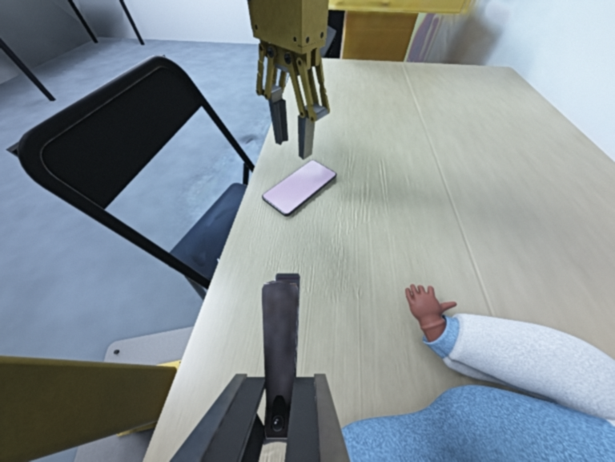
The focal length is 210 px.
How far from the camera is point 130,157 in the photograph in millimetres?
478

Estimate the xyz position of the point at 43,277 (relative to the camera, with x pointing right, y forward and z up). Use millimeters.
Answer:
(-1366, 1097, -238)

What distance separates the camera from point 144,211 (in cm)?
134.7

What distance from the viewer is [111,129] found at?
0.45 metres

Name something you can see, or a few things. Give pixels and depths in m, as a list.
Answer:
- black chair (134, 117): 0.496 m
- phone (290, 201): 0.404 m

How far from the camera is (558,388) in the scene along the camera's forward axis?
192 mm

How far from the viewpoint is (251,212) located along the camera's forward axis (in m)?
0.40

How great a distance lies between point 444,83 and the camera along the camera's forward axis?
2.375ft

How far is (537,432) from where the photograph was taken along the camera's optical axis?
172mm

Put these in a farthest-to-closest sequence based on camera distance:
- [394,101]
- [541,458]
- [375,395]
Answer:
[394,101]
[375,395]
[541,458]

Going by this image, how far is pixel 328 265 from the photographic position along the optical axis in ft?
1.11

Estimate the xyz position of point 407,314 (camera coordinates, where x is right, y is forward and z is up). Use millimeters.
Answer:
(142, 298, -117)

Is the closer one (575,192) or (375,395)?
(375,395)

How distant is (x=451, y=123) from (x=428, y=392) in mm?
635

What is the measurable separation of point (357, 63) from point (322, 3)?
29.84 inches

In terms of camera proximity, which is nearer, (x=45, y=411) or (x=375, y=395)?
(x=375, y=395)

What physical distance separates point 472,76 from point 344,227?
84.0 cm

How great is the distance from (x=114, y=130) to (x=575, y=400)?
79.8 cm
